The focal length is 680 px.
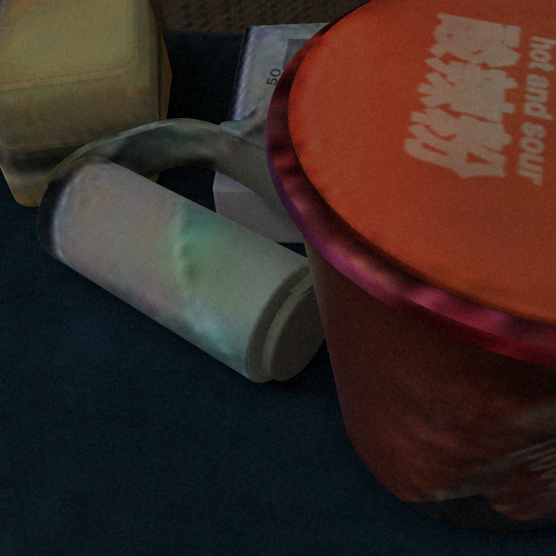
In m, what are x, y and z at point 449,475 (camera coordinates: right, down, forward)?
(0.041, 0.047, 0.161)

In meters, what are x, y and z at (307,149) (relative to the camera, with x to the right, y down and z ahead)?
(0.005, -0.023, 0.124)

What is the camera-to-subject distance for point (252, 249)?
0.217m

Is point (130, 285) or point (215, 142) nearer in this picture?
point (130, 285)

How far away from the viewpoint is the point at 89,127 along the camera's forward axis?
27.4 centimetres

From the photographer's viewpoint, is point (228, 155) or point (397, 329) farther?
point (228, 155)

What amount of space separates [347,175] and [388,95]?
0.99 inches

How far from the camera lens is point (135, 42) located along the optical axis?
27.0cm

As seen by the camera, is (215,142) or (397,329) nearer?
(397,329)

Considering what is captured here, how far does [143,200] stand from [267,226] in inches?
2.19

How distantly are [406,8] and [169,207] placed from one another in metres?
0.109

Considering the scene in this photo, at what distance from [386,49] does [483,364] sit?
2.82 inches

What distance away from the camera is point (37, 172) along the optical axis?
0.962 feet

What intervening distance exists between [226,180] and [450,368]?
0.167 metres

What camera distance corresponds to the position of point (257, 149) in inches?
9.68

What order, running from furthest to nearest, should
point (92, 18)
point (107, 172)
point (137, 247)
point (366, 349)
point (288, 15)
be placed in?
1. point (288, 15)
2. point (92, 18)
3. point (107, 172)
4. point (137, 247)
5. point (366, 349)

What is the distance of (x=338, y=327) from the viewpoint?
0.480 ft

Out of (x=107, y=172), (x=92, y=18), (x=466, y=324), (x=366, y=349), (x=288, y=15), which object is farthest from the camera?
(x=288, y=15)

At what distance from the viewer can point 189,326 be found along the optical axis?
0.721ft

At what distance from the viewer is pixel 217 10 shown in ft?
2.904

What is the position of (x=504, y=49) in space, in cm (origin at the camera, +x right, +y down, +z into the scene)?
(4.7, -4.7, 14.1)

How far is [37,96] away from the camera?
0.262 m
